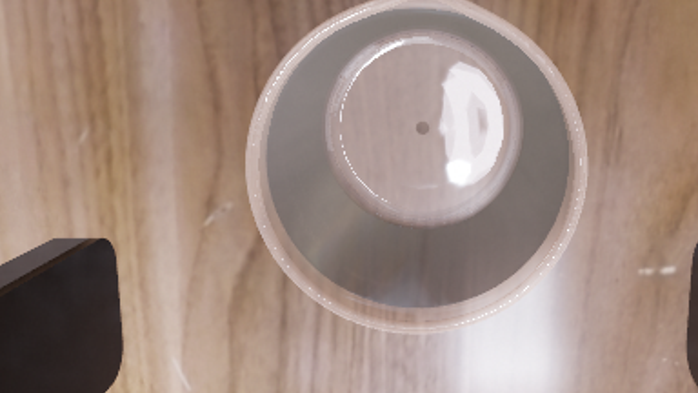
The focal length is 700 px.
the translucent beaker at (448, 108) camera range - 23.4 cm
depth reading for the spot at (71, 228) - 26.1 cm
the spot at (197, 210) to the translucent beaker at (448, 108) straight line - 9.6 cm
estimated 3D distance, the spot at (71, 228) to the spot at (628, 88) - 20.2 cm
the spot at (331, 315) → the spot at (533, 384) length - 7.8 cm
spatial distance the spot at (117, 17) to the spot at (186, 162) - 5.4 cm
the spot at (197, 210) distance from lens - 25.4 cm
